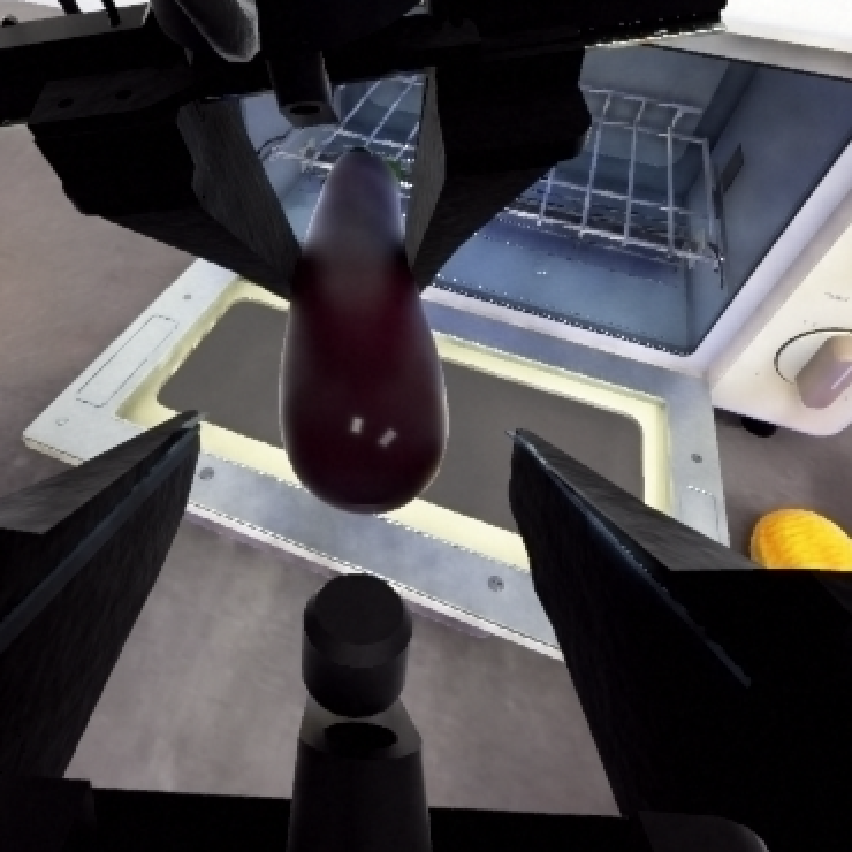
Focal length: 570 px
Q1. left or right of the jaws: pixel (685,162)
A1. Right

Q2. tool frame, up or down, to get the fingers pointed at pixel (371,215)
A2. Up

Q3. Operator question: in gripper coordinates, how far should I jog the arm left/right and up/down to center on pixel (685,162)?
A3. Right by 23cm / up by 4cm

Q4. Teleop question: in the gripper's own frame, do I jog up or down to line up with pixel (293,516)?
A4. Down

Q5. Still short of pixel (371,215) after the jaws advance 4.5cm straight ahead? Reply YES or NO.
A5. YES

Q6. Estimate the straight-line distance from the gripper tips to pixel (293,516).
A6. 10cm

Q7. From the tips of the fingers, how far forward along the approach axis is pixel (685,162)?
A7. 31cm

